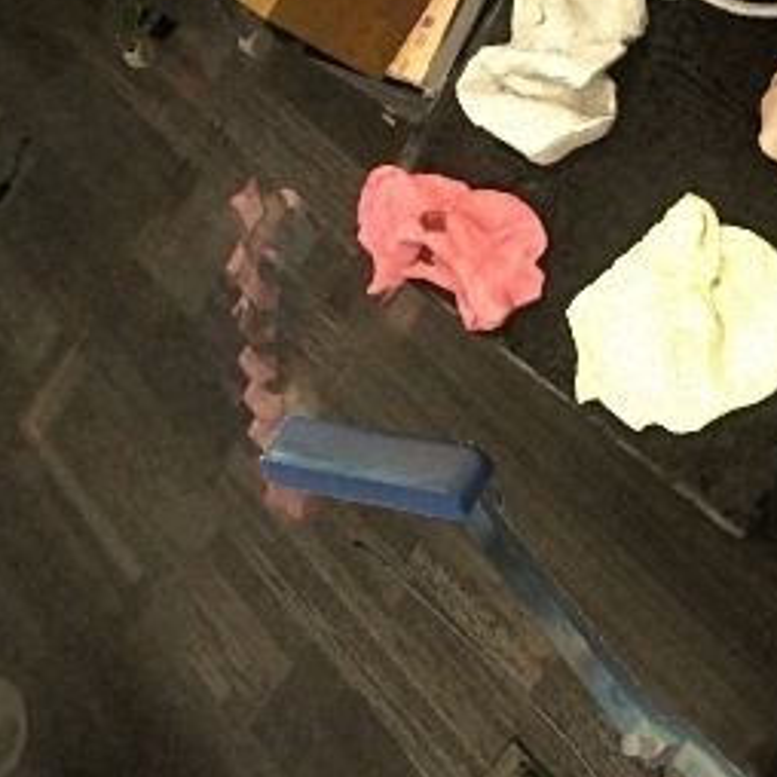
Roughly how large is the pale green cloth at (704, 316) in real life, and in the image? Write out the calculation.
Actual size ≈ 22.6 cm
Opposite edges: (608, 407), (776, 250)
Size in pixels = sqrt((776 - 608)^2 + (407 - 250)^2) = 230 px
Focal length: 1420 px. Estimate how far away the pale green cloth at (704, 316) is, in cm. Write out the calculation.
Depth = focal length * actual size / size in pixels = 1420 * 22.6 / 230 = 139.5 cm
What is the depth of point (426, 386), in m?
2.68
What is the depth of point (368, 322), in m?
2.78
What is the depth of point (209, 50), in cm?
316.9
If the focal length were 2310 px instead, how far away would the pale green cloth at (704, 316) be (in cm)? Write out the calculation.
Depth = focal length * actual size / size in pixels = 2310 * 22.6 / 230 = 227.0 cm
